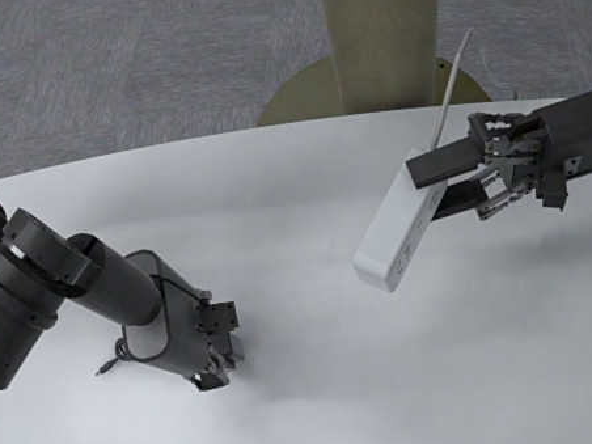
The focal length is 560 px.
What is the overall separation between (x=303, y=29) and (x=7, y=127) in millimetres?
1170

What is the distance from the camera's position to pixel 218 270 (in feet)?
2.345

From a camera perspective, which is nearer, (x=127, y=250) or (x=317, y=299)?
(x=317, y=299)

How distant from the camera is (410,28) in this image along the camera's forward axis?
2.175ft

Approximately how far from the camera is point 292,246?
708 millimetres

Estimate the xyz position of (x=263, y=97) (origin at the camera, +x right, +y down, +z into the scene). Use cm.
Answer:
(-10.4, -39.5, 173.7)

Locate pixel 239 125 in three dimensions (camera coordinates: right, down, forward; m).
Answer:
(-0.178, -0.302, 1.712)

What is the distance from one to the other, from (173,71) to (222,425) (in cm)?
148.6

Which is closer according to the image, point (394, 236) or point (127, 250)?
point (394, 236)

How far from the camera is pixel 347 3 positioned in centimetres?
63.2

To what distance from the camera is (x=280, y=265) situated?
701 millimetres

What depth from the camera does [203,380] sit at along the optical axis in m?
0.562

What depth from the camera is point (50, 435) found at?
0.667 metres

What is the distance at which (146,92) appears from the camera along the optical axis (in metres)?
1.847

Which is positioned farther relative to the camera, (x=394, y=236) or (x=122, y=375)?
(x=122, y=375)

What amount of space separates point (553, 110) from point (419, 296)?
0.307 metres

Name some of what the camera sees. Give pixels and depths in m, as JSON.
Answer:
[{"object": "white power strip", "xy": [377, 267], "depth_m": 0.419}]

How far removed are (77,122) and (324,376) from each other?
156.5cm
